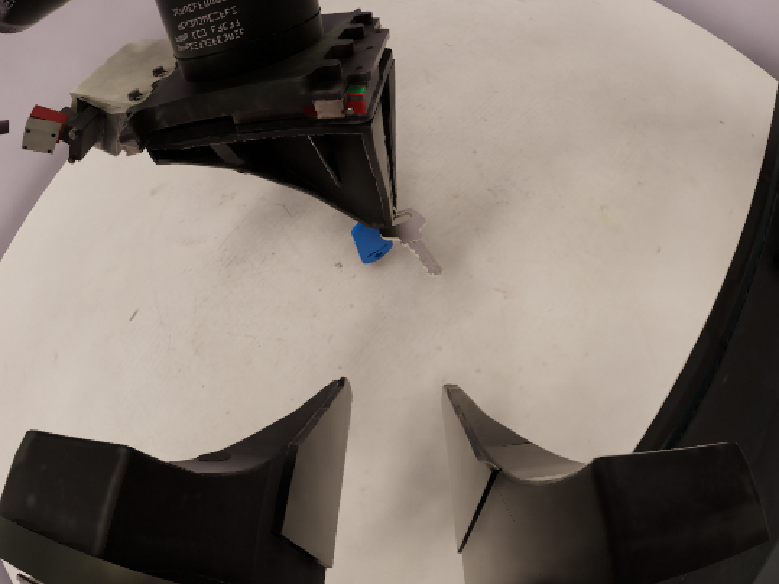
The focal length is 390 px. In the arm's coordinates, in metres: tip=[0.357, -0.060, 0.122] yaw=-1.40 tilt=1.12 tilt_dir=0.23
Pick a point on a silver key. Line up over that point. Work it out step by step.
Silver key: pixel (401, 232)
Spot straight below the gripper: (418, 401)
Gap right in the picture ≈ -0.001 m
Gap up in the picture ≈ 0.080 m
Picture right, in the arm's axes = (cos(yaw), sin(yaw)) = (cos(-1.40), sin(-1.40)) = (0.170, -0.985)
Picture up, in the arm's axes = (-sin(yaw), cos(yaw)) = (0.985, 0.170)
Move = gap right · picture right + gap up · picture up = -0.001 · (0.170, -0.985) + 0.080 · (0.985, 0.170) = (0.079, 0.015) m
Goal = tip + move = (0.357, -0.060) + (0.079, 0.015) = (0.436, -0.045) m
Length of the move = √(0.079² + 0.015²) = 0.080 m
Lined up before the move (within 0.02 m)? 0.080 ≥ 0.02, so no
